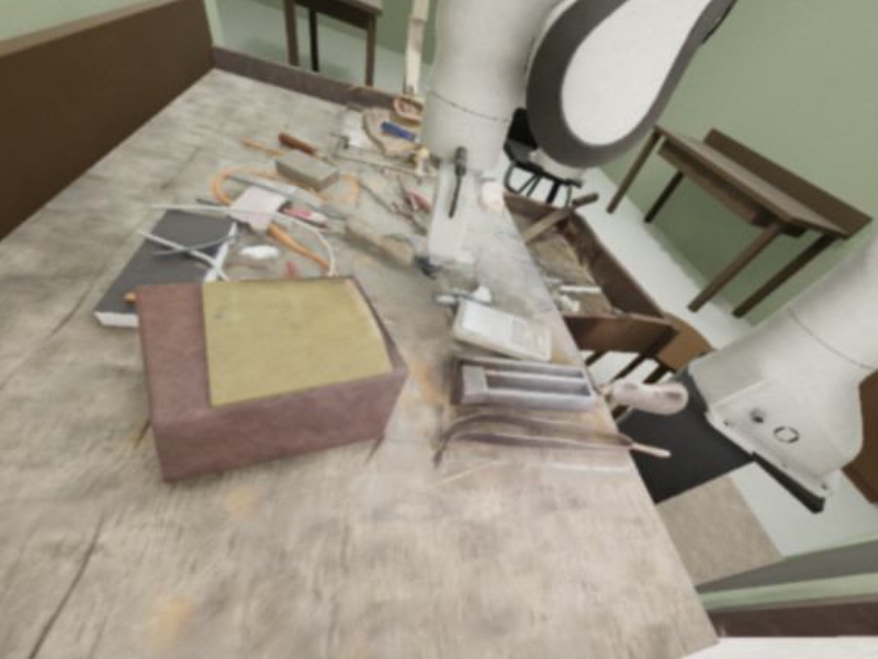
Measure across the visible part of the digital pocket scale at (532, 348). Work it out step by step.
True span ≈ 12.7 cm
Edges: (455, 316), (551, 348)
Span in pixels = √((551 - 455)² + (348 - 316)²) = 101 px
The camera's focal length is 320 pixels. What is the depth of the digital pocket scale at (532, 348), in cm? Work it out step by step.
Distance = focal length × true span / span in pixels = 320 × 12.7 / 101 = 40.2 cm
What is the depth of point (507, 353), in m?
0.398
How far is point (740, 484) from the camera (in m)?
1.396
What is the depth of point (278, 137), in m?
0.559
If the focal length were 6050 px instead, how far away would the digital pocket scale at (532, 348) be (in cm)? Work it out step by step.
Distance = focal length × true span / span in pixels = 6050 × 12.7 / 101 = 760.7 cm
